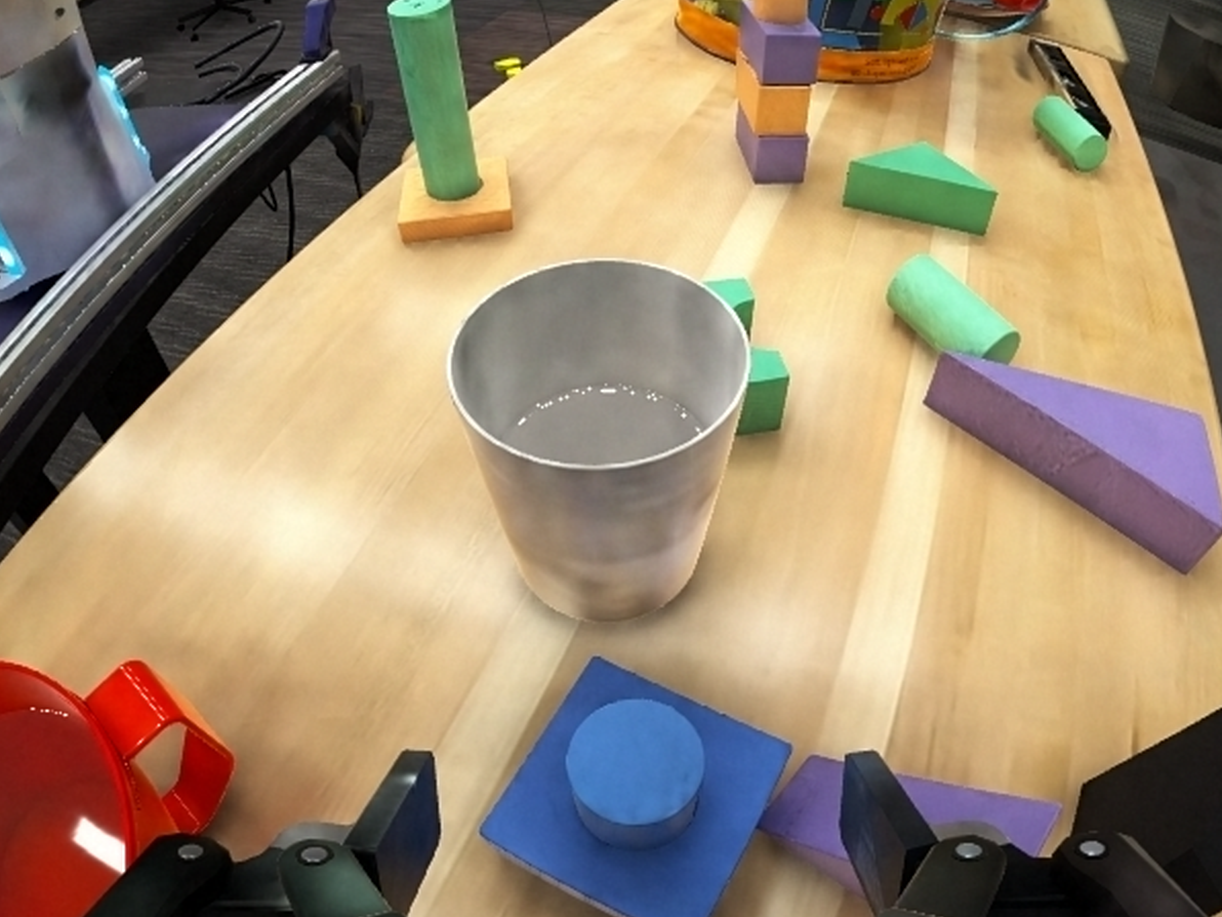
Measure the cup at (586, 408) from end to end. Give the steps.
Real size ≈ 13.2 cm
Opposite edges: (536, 594), (627, 260)
Size in pixels = √((627 − 536)² + (594 − 260)²) = 346 px
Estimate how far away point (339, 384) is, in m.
0.399
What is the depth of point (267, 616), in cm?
29.7
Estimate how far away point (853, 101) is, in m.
0.655
